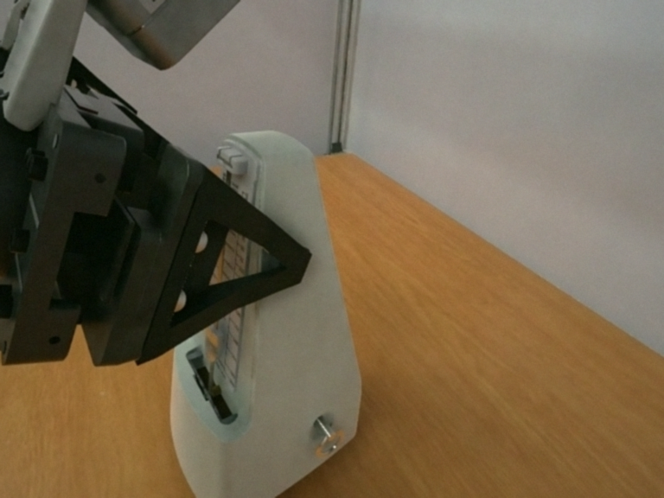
the surface at 360,262 minus the surface at 431,354 depth: 12.2 cm
the surface at 345,98 minus the surface at 300,472 depth: 58.8 cm
the surface at 590,294 minus the surface at 41,38 depth: 36.5 cm
the surface at 440,402 camera distance: 32.6 cm
measured distance the surface at 41,38 to the surface at 590,294: 53.3 cm
distance from the surface at 440,402 to the surface at 345,98: 67.0 cm
the surface at 360,262 to the surface at 431,354 dist: 15.9 cm
